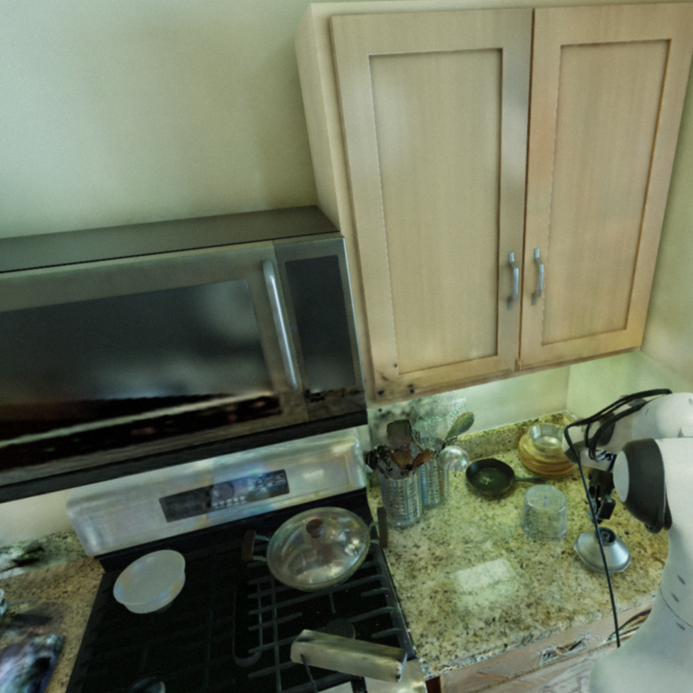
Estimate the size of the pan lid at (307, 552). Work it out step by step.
True size ≈ 26.9 cm
Edge pixels: (270, 571), (365, 524)
Apparent size = √((365 - 270)² + (571 - 524)²) = 106 px
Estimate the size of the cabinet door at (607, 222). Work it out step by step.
True size ≈ 72.1 cm
Edge pixels: (602, 352), (616, 5)
Apparent size = √((616 - 602)² + (352 - 5)²) = 347 px
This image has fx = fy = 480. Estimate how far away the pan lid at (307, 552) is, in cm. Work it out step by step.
Depth = focal length · true size / apparent size = 480 · 26.9 / 106 = 121.8 cm
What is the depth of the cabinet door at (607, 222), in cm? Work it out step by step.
Depth = focal length · true size / apparent size = 480 · 72.1 / 347 = 99.7 cm
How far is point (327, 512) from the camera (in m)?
1.35
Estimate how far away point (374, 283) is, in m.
0.99
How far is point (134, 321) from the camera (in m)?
0.82
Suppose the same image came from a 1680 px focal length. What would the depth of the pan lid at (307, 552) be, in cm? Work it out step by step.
Depth = focal length · true size / apparent size = 1680 · 26.9 / 106 = 426.3 cm
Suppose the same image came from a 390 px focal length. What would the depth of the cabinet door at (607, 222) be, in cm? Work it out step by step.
Depth = focal length · true size / apparent size = 390 · 72.1 / 347 = 81.0 cm
